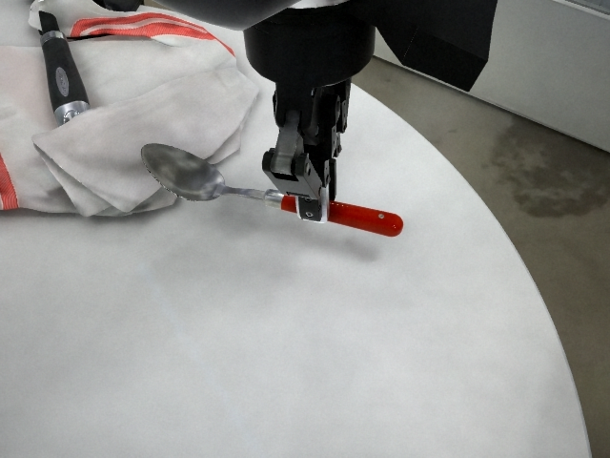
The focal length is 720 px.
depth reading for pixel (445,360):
475 millimeters
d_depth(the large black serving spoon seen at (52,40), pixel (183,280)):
134 millimeters
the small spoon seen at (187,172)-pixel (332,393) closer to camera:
pixel (332,393)
